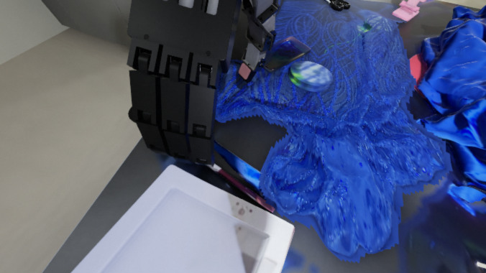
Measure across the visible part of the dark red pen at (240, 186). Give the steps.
Physical size ≈ 11.7 cm
Endpoints: (218, 170), (273, 210)
Size in pixels = √((273 − 218)² + (210 − 170)²) = 68 px
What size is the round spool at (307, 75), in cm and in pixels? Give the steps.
Physical size ≈ 10.4 cm
Endpoints: (290, 69), (330, 83)
Size in pixels = √((330 − 290)² + (83 − 69)²) = 42 px
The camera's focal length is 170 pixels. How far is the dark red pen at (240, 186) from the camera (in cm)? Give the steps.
Depth = focal length × physical size / size in pixels = 170 × 11.7 / 68 = 29.2 cm
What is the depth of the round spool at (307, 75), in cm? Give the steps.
Depth = focal length × physical size / size in pixels = 170 × 10.4 / 42 = 42.1 cm
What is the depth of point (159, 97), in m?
0.205
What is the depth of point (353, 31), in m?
0.540
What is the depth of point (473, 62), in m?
0.420
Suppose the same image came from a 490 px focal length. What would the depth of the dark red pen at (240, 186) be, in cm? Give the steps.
Depth = focal length × physical size / size in pixels = 490 × 11.7 / 68 = 84.3 cm
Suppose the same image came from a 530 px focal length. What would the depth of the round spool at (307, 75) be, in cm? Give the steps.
Depth = focal length × physical size / size in pixels = 530 × 10.4 / 42 = 131.2 cm
